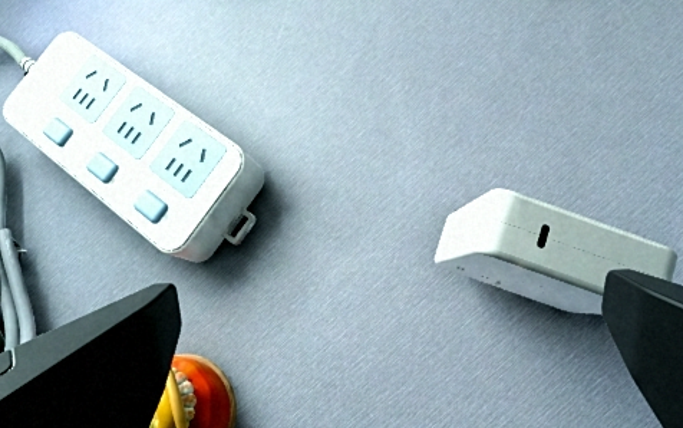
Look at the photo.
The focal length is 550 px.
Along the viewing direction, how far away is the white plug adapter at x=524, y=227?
about 19.1cm
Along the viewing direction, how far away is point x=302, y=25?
about 34.3cm
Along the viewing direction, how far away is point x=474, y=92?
about 30.3cm
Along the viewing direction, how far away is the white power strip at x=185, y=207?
about 29.4cm
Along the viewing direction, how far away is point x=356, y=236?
about 29.9cm
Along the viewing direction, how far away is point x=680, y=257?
about 25.6cm
